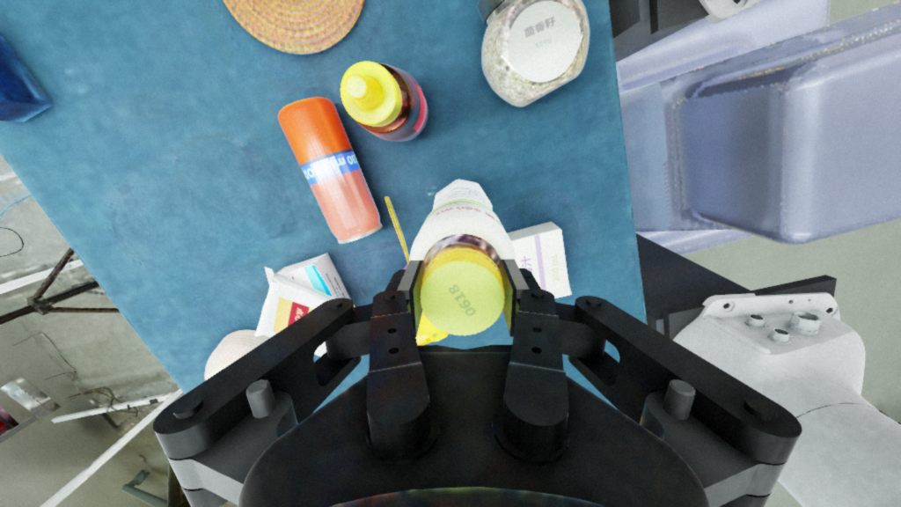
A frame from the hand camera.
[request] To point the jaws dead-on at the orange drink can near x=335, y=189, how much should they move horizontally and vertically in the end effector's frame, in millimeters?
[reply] Left 128 mm, up 21 mm.
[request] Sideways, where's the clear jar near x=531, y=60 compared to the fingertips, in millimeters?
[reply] Right 59 mm.
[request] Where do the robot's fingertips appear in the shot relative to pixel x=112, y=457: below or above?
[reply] Above.
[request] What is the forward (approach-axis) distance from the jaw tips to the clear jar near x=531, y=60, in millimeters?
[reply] 161 mm.
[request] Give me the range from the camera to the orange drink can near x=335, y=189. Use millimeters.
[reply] 310 mm.
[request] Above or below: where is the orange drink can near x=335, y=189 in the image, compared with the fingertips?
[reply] Above.
